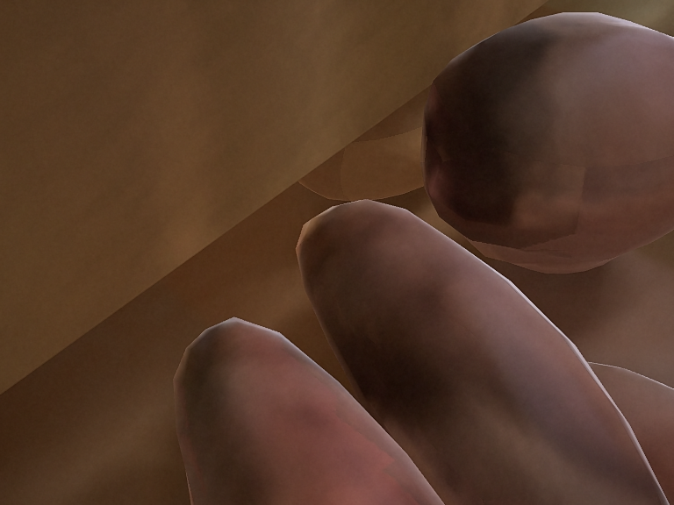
Report the depth difference of the sweet potato located at 536,180 with respect to the spot at pixel 56,249. A rough figure will do.
Answer:
3 cm.
Along the optical axis, what's the offset from the spot at pixel 354,474 to the spot at pixel 627,185? A rough figure will do.
Answer:
6 cm.
Give the depth of the spot at pixel 91,170 relative to the camera. A rough figure will do.
Answer:
20 cm.
the depth at the spot at pixel 606,227? A rough figure will do.
Answer:
24 cm.
Report the depth value at the spot at pixel 32,321. A rough figure will do.
Answer:
21 cm.
Quick sanity check: the spot at pixel 357,108 more than 10 cm out from the camera?
Answer:
Yes.
Between the sweet potato located at 536,180 and the spot at pixel 627,185, what's the distance? A rough figure will do.
Answer:
3 cm.
